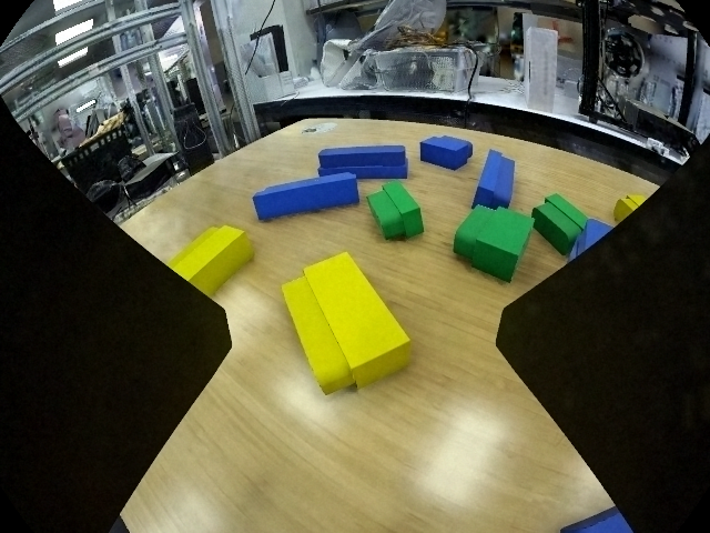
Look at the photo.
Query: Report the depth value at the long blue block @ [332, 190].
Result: About 32.8 centimeters.
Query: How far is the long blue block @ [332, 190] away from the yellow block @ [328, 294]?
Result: About 17.1 centimeters.
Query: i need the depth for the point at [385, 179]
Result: About 38.4 centimeters.
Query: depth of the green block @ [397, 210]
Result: About 26.7 centimeters.
